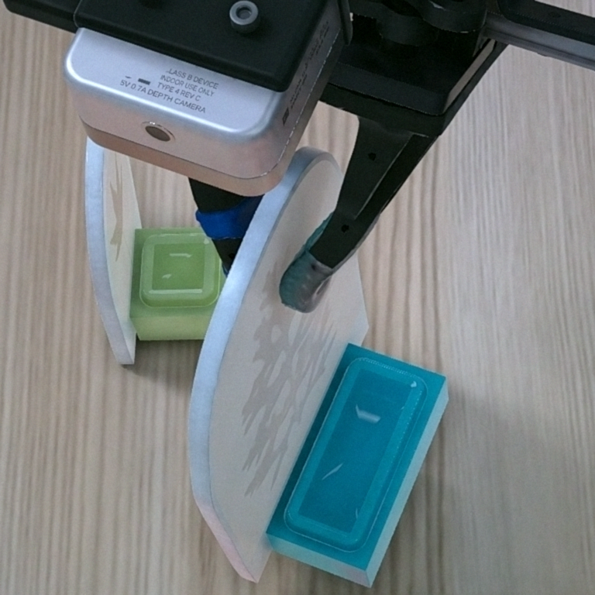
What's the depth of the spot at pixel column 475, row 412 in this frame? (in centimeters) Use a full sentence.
In camera coordinates, the spot at pixel column 475, row 412 has a depth of 58.1 centimetres.
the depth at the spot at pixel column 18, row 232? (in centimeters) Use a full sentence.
The depth of the spot at pixel column 18, row 232 is 62.5 centimetres.
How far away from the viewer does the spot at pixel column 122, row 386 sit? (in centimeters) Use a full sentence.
The spot at pixel column 122, row 386 lies at roughly 59.7 centimetres from the camera.
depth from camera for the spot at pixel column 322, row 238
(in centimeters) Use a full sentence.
The picture puts the spot at pixel column 322, row 238 at a depth of 42.7 centimetres.
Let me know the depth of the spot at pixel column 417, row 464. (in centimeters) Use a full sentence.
The range from the camera to the spot at pixel column 417, row 464 is 54.8 centimetres.
